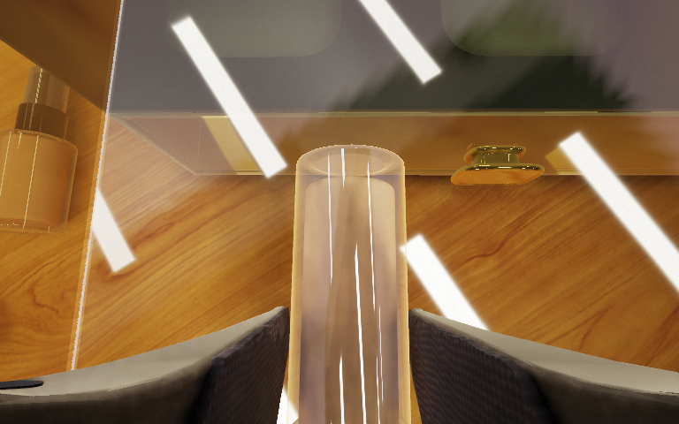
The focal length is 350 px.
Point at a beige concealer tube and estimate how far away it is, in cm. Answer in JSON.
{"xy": [346, 324], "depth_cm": 8.0}
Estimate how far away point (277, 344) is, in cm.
8.1
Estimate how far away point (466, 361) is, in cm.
5.5
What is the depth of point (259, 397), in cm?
6.4
